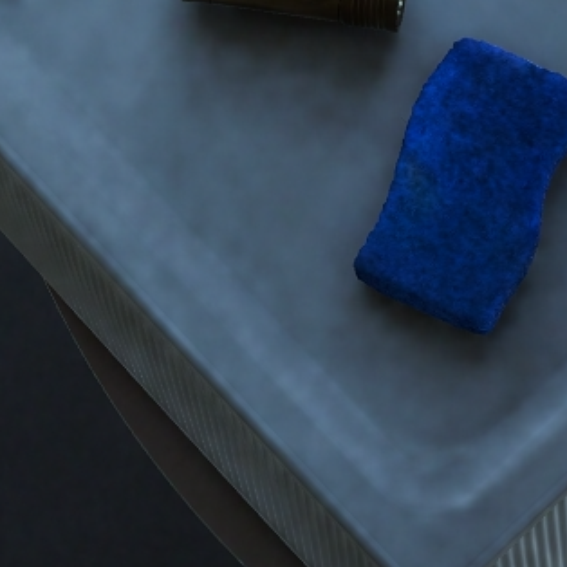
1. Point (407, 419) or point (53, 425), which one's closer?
point (407, 419)
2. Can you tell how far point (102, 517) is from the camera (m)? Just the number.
1.916
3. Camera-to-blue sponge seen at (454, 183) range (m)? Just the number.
1.010
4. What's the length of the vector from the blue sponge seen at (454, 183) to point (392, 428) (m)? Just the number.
0.101
